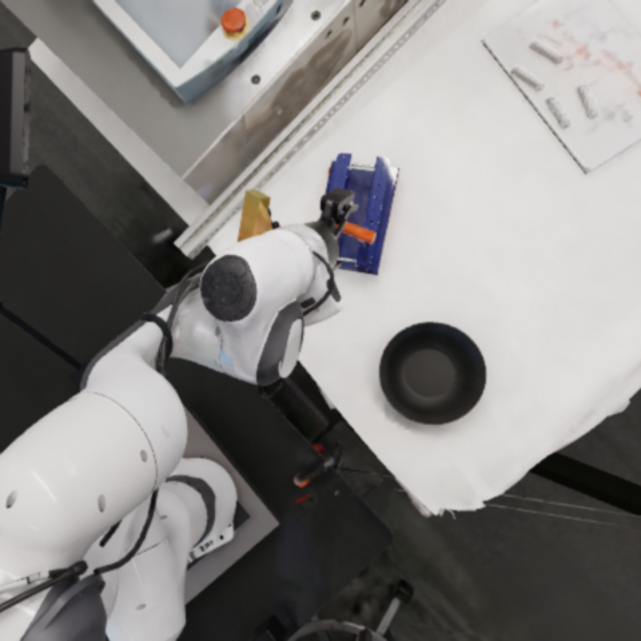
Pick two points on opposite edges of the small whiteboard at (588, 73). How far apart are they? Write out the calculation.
Physical size ≈ 30.2 cm
Edge pixels: (533, 4), (640, 140)
Size in pixels = √((640 − 533)² + (140 − 4)²) = 173 px
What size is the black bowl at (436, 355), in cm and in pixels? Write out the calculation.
Physical size ≈ 16.9 cm
Edge pixels: (379, 373), (485, 373)
Size in pixels = 485 − 379 = 106 px
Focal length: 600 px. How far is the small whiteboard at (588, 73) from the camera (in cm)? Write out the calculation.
Depth = focal length × physical size ÷ size in pixels = 600 × 30.2 ÷ 173 = 104.7 cm
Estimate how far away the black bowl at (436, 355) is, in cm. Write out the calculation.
Depth = focal length × physical size ÷ size in pixels = 600 × 16.9 ÷ 106 = 95.7 cm
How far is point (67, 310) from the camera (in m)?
1.26
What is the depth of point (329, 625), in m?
1.57
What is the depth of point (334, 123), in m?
1.13
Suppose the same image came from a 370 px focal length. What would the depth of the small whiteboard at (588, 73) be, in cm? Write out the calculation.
Depth = focal length × physical size ÷ size in pixels = 370 × 30.2 ÷ 173 = 64.6 cm
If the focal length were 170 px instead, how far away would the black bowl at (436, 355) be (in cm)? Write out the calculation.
Depth = focal length × physical size ÷ size in pixels = 170 × 16.9 ÷ 106 = 27.1 cm
